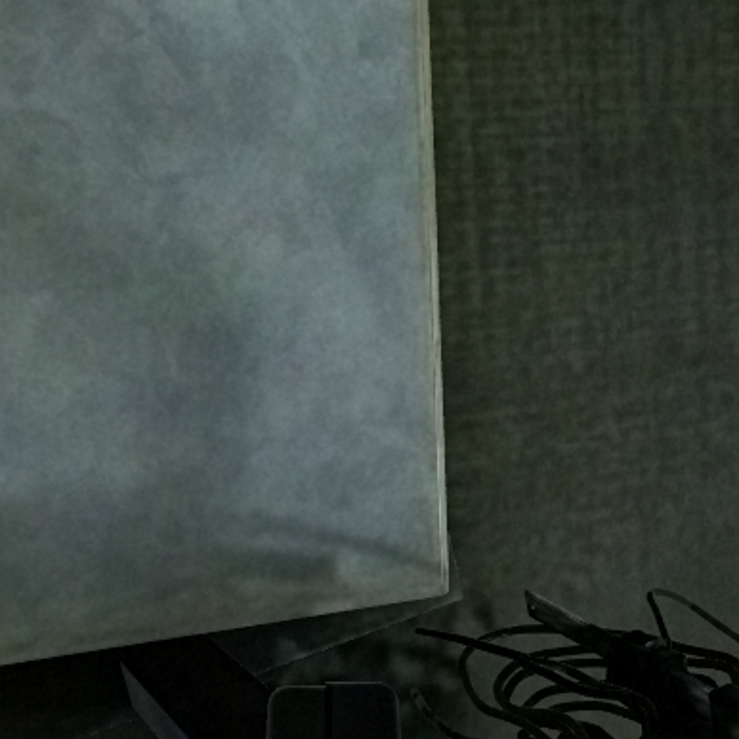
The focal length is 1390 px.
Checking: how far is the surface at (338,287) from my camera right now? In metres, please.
Looks like 0.887 m.
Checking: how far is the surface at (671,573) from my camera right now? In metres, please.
Looks like 1.552 m.
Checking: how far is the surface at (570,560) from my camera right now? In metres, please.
Looks like 1.498 m.
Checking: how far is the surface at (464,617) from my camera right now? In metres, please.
Looks like 1.451 m.
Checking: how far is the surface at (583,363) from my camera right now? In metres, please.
Looks like 1.486 m.
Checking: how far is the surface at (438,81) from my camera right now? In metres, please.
Looks like 1.395 m.
